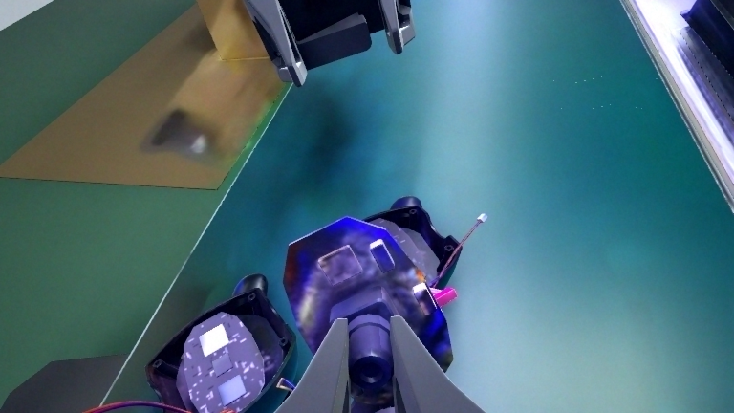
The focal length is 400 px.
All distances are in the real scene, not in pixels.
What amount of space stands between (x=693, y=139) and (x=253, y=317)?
377mm

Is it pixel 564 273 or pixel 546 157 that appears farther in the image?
pixel 546 157

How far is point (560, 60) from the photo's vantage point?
449 mm

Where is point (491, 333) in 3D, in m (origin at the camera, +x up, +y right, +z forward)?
(-0.078, 0.077, 0.250)

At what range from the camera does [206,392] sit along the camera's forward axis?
8.64 inches

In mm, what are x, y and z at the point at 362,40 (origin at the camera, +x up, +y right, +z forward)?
(119, -3, 290)

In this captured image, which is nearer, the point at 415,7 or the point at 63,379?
the point at 415,7

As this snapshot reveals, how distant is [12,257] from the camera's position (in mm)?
1482

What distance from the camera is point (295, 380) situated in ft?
0.813

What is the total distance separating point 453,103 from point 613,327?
26.2 centimetres

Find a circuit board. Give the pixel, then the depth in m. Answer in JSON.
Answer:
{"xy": [214, 377], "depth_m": 0.225}

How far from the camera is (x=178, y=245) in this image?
140.1cm

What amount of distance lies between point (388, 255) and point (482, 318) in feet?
0.559

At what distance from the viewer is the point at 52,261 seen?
1438 millimetres

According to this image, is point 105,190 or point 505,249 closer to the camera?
point 505,249

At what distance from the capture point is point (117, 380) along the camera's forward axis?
0.265m

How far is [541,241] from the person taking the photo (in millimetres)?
290

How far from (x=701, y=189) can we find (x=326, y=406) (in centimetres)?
35.0
